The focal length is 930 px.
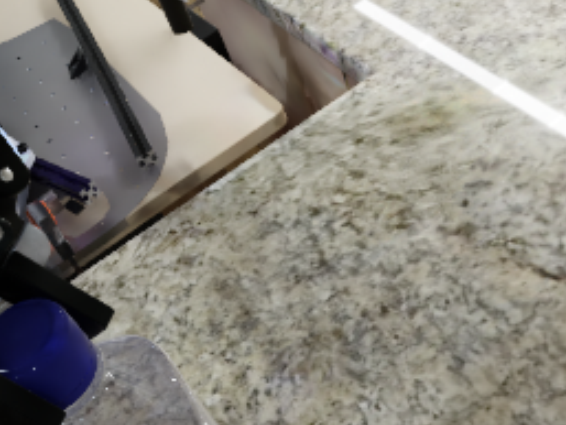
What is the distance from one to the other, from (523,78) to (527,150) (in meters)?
0.10

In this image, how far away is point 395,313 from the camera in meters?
0.72

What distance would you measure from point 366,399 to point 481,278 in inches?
5.24

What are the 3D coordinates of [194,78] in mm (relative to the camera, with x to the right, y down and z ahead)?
(-104, -158, 1096)

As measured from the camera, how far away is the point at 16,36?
129.0cm

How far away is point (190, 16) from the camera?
119.5cm

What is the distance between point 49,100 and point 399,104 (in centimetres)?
48.2

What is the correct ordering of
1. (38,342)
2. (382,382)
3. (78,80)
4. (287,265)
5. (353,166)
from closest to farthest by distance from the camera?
(38,342), (382,382), (287,265), (353,166), (78,80)

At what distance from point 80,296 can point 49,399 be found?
3.3 centimetres

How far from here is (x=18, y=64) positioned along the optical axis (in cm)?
122.8

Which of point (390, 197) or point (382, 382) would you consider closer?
point (382, 382)

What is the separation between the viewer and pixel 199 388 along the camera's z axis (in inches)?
28.59

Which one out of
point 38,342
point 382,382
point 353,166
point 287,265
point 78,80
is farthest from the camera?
point 78,80

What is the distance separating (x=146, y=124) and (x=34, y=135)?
15.1 centimetres

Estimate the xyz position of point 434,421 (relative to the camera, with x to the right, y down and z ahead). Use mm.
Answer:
(106, 146, 646)

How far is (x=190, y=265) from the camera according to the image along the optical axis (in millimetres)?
822

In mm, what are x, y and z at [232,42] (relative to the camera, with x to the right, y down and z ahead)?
(-77, -258, 1421)

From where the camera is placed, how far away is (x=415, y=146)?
0.84 metres

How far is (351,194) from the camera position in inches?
32.34

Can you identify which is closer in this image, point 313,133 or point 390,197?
point 390,197

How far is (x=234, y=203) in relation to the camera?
85.9 cm

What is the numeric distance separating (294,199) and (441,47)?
0.742 ft
